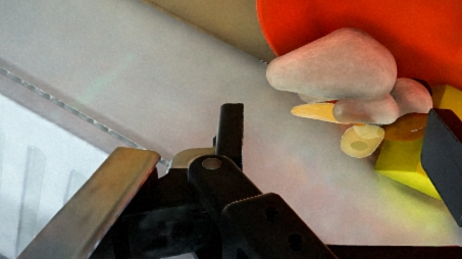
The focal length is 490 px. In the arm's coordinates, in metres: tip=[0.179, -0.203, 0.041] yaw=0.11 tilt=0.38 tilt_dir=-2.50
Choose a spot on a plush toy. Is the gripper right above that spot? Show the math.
Plush toy: at (317, 65)
Spot straight below the gripper: (343, 93)
Gap right in the image ~ -0.011 m
Gap up in the image ~ 0.010 m
Image right, in the arm's axes = (cos(yaw), sin(yaw)) = (cos(0.11), sin(0.11)) = (0.994, 0.110)
Image up, in the arm's axes = (-sin(yaw), cos(yaw)) = (-0.110, 0.994)
Move = gap right * image right + gap up * image up = -0.011 * (0.994, 0.110) + 0.010 * (-0.110, 0.994) = (-0.012, 0.009) m
Target = tip + move = (0.179, -0.203) + (-0.012, 0.009) = (0.167, -0.194) m
Length of the move = sqrt((-0.012)**2 + 0.009**2) = 0.015 m
Lined up (within 0.02 m)? 0.015 < 0.02, so yes
